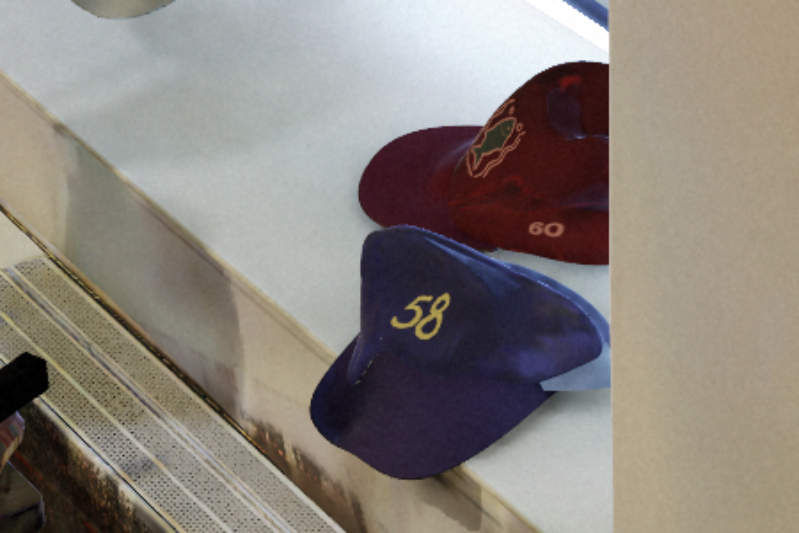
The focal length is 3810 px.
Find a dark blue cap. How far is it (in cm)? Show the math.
Pixel: (437, 318)
Edges: (433, 475), (504, 261)
Span in pixels = √((504 − 433)² + (475 − 261)²) = 225 px
True span ≈ 17.0 cm
Depth = focal length × true span ÷ span in pixels = 3810 × 17.0 ÷ 225 = 287.9 cm
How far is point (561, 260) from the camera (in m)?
2.930
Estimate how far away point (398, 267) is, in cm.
278.5
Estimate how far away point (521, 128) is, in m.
2.980
